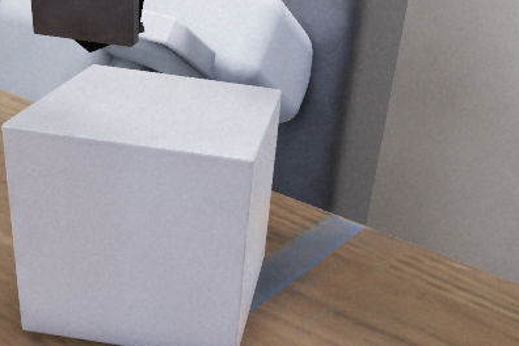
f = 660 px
1. Teleop here, how wide is the white cube so I can set the jaws, in meters?
0.078 meters
2. Give me the depth of the white cube. Measure in meters.
0.177 meters
